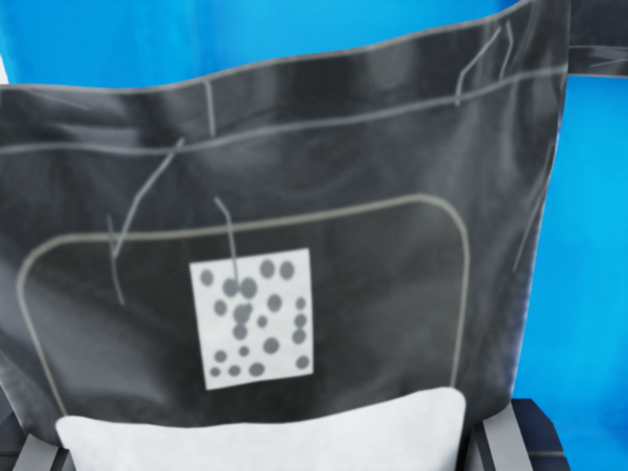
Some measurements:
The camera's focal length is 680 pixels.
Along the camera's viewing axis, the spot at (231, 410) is 3 inches out.
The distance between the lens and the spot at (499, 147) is 3 inches.
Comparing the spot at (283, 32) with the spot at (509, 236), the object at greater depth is the spot at (283, 32).
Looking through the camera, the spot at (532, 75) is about 3 inches away.
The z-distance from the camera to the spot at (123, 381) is 3 inches.
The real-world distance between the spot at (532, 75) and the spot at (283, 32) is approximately 5 inches.
